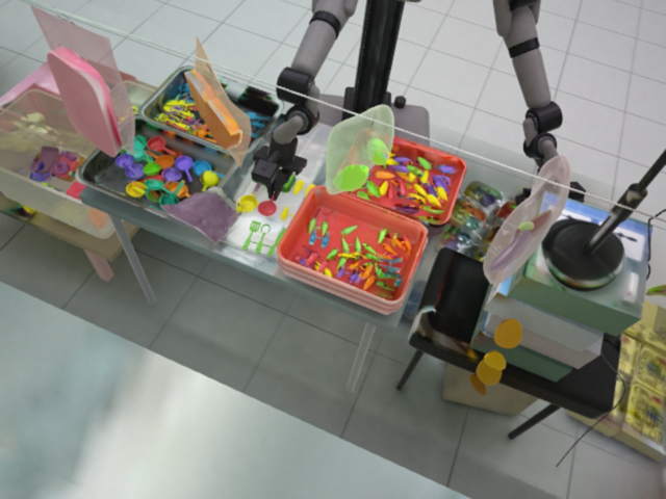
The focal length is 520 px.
<question>Depth reading at the black stool at [435, 331]?</question>
<answer>about 1.14 m</answer>
<question>From where this photo was taken, how far away is the translucent green bag at [352, 153]?</question>
<answer>about 0.74 m</answer>
<question>Estimate how far from the lens the transparent toy bag at [483, 197] is.</question>
<answer>about 1.85 m</answer>
